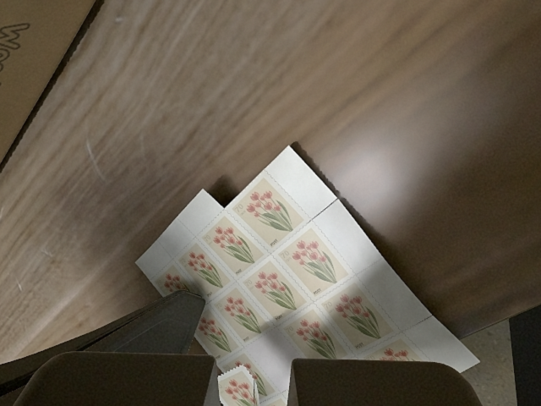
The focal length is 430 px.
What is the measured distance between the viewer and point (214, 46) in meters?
0.156

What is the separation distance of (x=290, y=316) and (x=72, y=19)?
0.472ft

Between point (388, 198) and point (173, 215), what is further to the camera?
point (173, 215)

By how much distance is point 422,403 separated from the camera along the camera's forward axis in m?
0.044

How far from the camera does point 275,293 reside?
172mm

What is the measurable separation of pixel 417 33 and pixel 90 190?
0.157 meters

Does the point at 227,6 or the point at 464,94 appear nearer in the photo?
the point at 464,94

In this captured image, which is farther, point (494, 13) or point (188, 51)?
point (188, 51)

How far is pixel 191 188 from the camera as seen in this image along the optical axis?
0.180m

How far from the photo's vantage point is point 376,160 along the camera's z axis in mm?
144

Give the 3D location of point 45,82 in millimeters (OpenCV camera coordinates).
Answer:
(-99, -53, 188)

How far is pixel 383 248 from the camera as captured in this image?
152mm

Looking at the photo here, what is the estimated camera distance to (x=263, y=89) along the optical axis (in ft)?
0.503

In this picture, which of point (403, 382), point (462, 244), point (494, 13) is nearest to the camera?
point (403, 382)

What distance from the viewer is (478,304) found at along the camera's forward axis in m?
0.144

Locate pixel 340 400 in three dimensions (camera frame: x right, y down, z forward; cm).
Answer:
(0.7, 2.0, 4.4)

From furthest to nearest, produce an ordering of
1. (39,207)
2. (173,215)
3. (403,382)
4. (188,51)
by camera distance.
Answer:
(39,207) → (173,215) → (188,51) → (403,382)

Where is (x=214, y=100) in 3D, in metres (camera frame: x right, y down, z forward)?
(-0.021, -0.039, 0.163)

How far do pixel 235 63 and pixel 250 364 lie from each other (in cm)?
12.7

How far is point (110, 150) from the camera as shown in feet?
0.633

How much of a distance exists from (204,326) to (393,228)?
0.327ft

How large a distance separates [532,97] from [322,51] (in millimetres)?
63

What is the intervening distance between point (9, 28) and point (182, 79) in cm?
6.0
